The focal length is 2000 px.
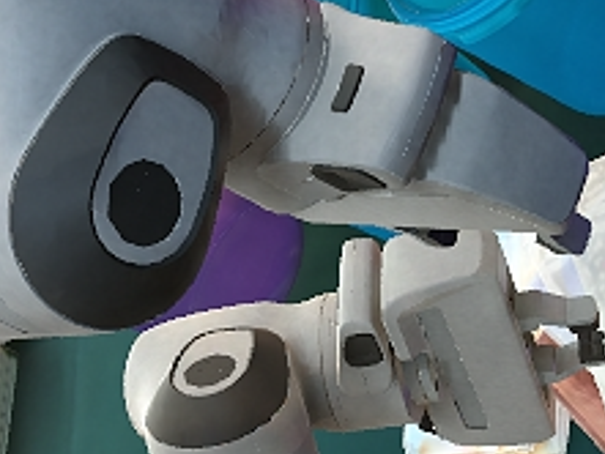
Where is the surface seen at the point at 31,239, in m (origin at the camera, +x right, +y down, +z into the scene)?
(-0.099, 0.005, 0.741)

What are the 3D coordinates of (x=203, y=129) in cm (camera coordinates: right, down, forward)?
(-3.7, -3.7, 76.9)

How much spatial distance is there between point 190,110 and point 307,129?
6.4 centimetres

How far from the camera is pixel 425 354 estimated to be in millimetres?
1211

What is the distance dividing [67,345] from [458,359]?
0.957 m

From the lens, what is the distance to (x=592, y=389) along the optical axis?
4.609 feet

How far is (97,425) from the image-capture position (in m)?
1.998

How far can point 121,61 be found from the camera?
75.7cm

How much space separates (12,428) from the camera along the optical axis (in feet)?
6.988

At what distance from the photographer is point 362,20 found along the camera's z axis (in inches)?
32.28

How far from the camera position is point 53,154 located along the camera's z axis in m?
0.742

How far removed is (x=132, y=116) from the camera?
75.0cm

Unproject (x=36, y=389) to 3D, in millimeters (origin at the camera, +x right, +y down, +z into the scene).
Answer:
(-279, 172, 2124)

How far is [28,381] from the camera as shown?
2.145 meters

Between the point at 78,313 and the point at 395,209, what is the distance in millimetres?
190

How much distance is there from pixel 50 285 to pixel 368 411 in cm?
50.1
